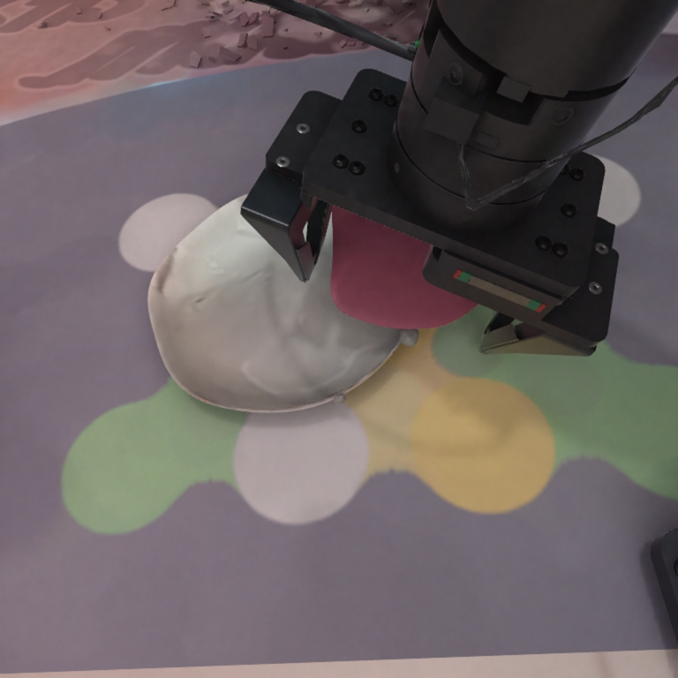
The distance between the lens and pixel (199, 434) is 273 millimetres.
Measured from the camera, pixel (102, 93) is 441 millimetres away.
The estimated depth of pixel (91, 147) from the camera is 405 millimetres.
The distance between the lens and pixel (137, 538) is 249 millimetres.
